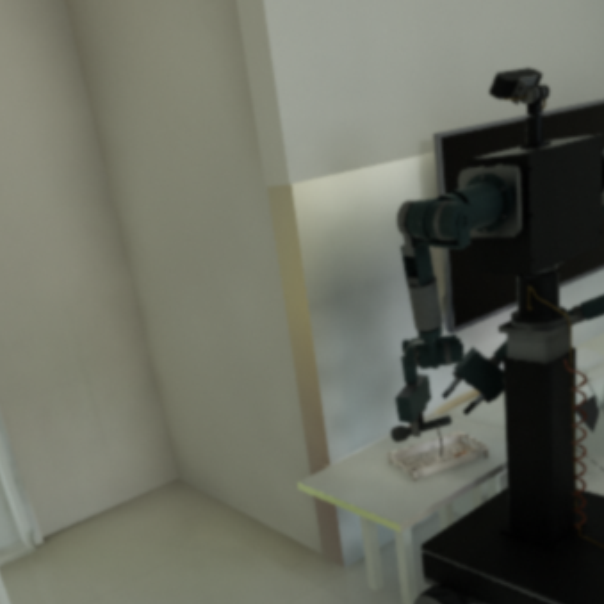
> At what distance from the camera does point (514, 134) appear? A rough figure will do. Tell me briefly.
It's about 2.7 m away.
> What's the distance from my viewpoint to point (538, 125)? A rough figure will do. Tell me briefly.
Maybe 1.8 m.
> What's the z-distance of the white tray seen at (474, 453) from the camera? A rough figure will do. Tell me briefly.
Depth: 2.2 m.
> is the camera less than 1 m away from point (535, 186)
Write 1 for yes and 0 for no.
0
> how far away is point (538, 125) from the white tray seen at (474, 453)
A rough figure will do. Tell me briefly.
Estimated: 1.0 m.
